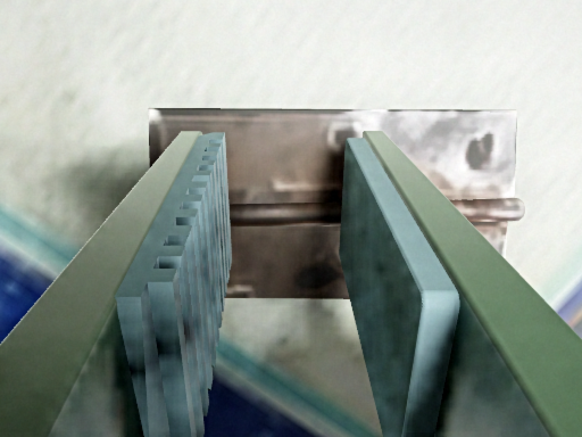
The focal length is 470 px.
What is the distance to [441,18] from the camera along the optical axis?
8.9cm

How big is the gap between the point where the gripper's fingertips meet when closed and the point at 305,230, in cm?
1.4

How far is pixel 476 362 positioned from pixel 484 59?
0.242 ft

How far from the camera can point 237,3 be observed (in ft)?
0.285

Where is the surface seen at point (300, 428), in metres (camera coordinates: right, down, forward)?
(0.002, 0.049, 0.109)

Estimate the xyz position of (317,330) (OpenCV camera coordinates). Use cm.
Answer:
(0.6, 2.5, 10.3)

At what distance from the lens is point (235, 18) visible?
0.287 feet

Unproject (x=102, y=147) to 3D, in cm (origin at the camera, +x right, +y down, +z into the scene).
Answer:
(-3.7, -1.4, 9.2)

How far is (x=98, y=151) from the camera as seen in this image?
0.092m

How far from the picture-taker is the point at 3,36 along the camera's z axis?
0.087 m

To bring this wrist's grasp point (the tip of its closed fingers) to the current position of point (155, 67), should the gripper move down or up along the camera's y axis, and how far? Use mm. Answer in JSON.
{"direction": "up", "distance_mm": 25}

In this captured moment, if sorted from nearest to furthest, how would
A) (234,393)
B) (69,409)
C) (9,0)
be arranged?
(69,409) < (9,0) < (234,393)

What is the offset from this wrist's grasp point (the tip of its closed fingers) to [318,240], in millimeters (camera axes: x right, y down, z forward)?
(7, 8, 13)

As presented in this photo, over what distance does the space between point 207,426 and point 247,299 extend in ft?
0.107

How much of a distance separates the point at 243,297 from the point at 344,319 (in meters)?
0.023

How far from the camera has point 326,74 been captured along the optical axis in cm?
9.0

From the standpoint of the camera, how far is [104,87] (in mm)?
90

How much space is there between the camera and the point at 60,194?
94 millimetres

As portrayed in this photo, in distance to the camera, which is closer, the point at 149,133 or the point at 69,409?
the point at 69,409

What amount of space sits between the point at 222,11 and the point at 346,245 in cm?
4.9

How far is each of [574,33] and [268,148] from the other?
2.46 inches

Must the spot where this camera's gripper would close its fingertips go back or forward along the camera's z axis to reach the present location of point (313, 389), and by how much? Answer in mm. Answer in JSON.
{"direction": "forward", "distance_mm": 24}

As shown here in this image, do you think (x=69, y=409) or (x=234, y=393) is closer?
(x=69, y=409)

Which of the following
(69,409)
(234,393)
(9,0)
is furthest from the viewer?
(234,393)

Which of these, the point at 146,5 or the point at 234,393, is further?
the point at 234,393

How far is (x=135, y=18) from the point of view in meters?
0.087

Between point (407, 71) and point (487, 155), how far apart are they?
0.074 feet
